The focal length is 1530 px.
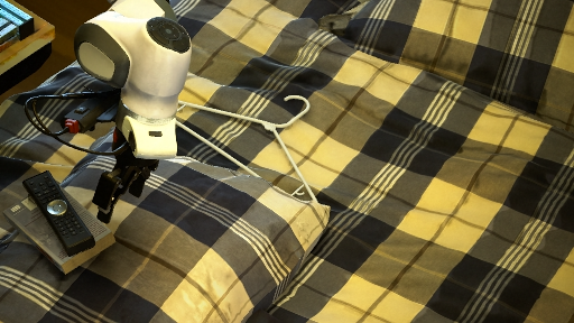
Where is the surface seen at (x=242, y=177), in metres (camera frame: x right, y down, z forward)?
(-0.080, 0.029, 2.767)

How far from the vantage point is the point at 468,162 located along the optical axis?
116.65 inches

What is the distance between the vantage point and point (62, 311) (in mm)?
2483

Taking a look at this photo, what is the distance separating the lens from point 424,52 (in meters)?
3.177

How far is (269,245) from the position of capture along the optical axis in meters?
2.651

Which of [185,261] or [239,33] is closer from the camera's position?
[185,261]

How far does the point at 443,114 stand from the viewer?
3.069 m

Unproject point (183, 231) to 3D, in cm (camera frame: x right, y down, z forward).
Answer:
(-17.6, 11.9, 259.3)

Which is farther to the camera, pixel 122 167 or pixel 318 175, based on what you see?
pixel 318 175

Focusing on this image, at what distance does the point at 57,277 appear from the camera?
251.8 cm

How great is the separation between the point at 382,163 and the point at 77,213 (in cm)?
68.7

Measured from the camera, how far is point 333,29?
3.244 meters

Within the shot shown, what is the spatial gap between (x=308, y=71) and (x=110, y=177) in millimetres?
908

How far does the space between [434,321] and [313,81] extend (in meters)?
0.658

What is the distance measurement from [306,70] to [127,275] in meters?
0.783

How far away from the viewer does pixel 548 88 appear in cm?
310.1

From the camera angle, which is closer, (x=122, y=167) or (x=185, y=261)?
(x=122, y=167)
